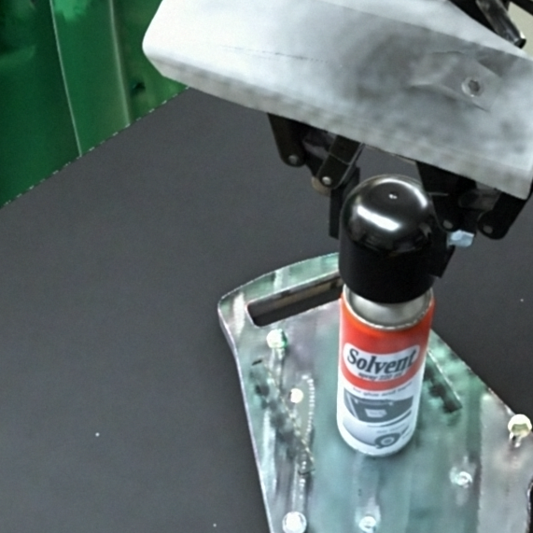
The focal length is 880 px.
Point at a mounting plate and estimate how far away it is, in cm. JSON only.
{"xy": [463, 463], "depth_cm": 58.0}
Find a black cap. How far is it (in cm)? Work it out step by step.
Location: (378, 259)
Edge pixels: (387, 174), (387, 304)
Size in pixels = 304 - 174 = 130 px
Actual size ≈ 6.5 cm
Distance = focal length · actual size / size in pixels = 880 · 6.5 / 130 = 44.0 cm
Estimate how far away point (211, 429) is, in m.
0.612
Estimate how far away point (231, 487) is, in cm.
58.4
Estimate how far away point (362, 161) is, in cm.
80.3
